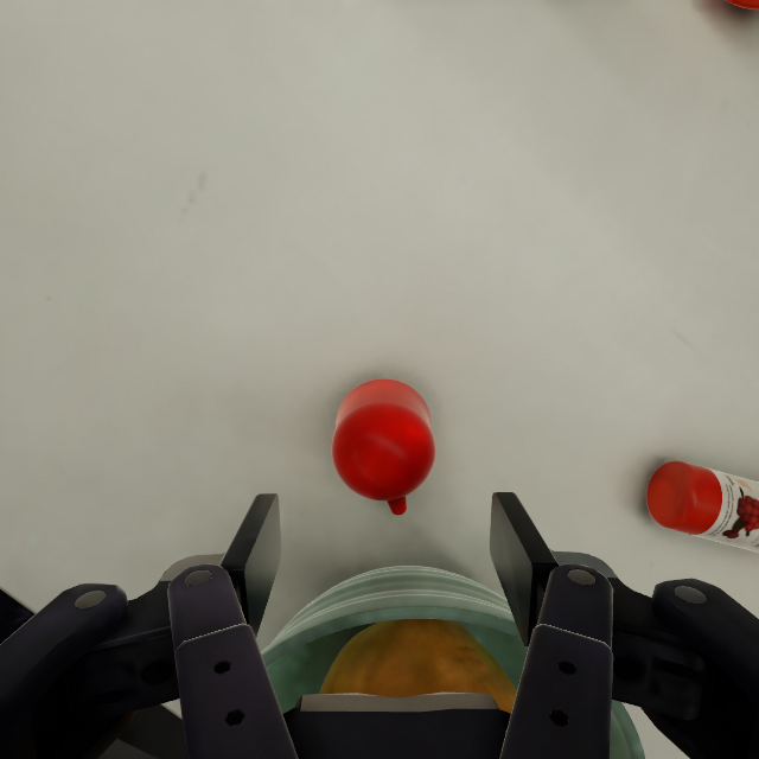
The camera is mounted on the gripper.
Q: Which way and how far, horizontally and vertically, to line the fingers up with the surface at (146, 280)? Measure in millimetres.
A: 108 mm left and 71 mm up
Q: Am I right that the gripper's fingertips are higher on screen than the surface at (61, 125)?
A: no
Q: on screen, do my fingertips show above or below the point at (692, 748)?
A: above
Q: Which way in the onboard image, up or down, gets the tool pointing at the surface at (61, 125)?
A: up
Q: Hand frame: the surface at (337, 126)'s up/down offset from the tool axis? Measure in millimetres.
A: 135 mm up
